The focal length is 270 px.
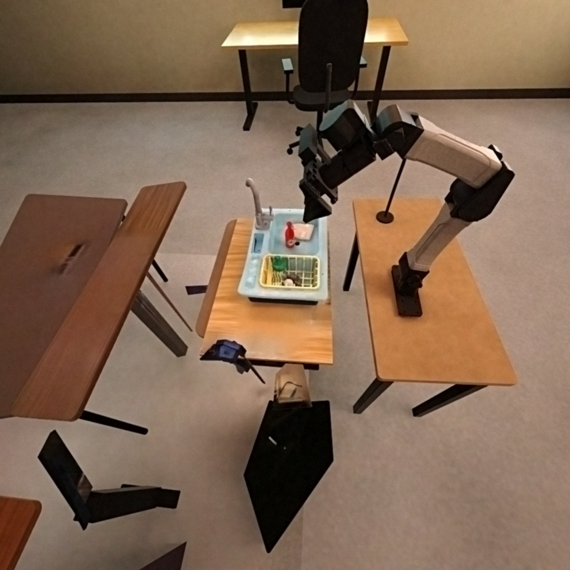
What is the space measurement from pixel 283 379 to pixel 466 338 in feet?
2.432

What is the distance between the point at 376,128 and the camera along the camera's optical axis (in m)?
0.533

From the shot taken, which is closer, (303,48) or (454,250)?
(454,250)

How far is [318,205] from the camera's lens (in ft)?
2.004

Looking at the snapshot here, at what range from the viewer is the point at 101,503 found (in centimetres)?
81.2

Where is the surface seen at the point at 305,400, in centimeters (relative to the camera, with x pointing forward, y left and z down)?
(117.1, -8.8, 50.2)

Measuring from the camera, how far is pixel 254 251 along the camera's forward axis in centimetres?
95.4

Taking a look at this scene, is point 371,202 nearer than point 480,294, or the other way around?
point 480,294

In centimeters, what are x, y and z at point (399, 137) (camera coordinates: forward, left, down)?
(47.2, -20.0, -25.9)

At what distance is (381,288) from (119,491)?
1113 mm

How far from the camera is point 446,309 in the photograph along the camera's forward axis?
2.873 ft

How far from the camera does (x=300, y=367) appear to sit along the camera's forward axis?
1.254 metres

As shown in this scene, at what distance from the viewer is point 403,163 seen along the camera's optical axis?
3.009 feet

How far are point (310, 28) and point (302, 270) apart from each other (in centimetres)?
187.6

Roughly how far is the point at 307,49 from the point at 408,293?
1.981 m

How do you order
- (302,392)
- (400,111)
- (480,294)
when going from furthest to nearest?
(302,392) → (480,294) → (400,111)

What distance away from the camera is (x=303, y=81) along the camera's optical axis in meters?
2.070
